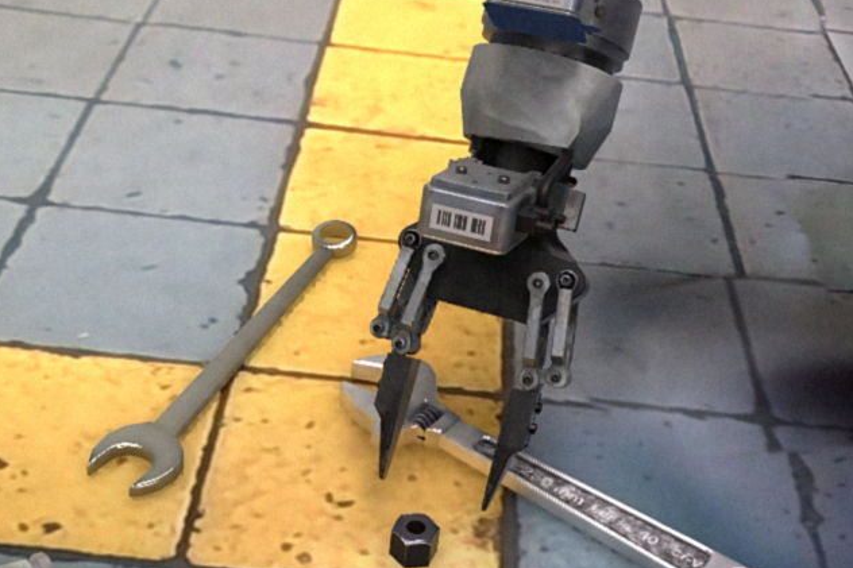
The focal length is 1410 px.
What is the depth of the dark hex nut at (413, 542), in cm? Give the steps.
True size ≈ 2.6 cm
Opposite edges: (411, 567), (417, 512)
Apparent size = sqrt((417 - 411)^2 + (567 - 512)^2) = 55 px
Distance = focal length * true size / apparent size = 1410 * 2.6 / 55 = 66.7 cm
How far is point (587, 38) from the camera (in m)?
0.66
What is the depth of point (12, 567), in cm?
55.2
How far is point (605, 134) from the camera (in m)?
0.67
